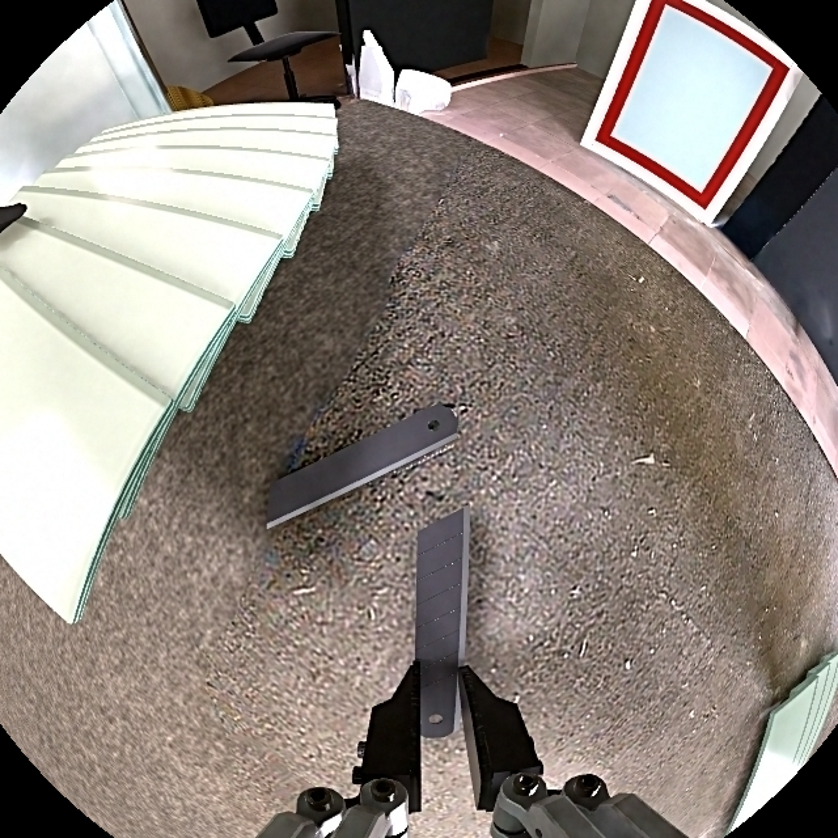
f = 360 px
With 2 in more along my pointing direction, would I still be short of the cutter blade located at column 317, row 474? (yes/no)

No.

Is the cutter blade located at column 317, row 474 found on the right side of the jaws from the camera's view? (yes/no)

No.

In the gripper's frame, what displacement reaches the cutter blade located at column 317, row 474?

Left: 2.0 in, then up: 2.8 in, then forward: 1.4 in.

